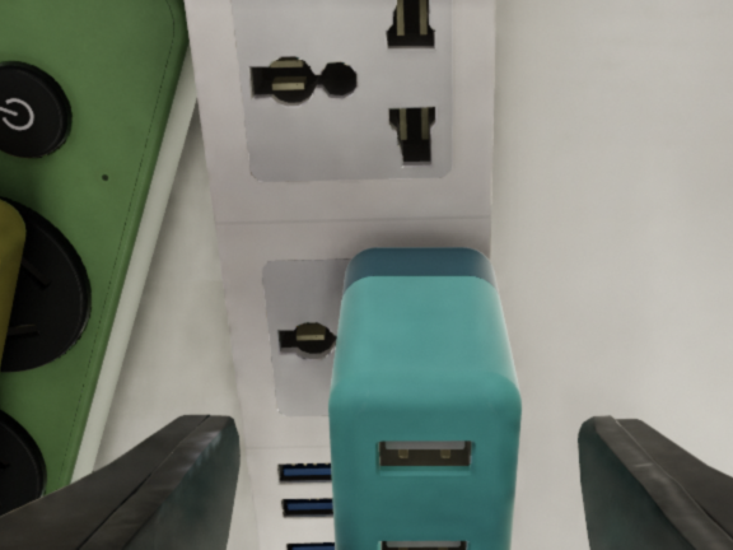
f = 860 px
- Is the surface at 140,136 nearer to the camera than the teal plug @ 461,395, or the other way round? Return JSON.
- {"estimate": "teal plug @ 461,395"}
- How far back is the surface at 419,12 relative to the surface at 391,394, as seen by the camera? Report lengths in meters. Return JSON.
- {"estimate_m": 0.030}
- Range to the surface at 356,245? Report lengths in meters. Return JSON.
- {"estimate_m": 0.155}
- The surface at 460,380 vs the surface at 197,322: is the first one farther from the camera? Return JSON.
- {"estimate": false}
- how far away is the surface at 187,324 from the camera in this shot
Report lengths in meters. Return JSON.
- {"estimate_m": 0.200}
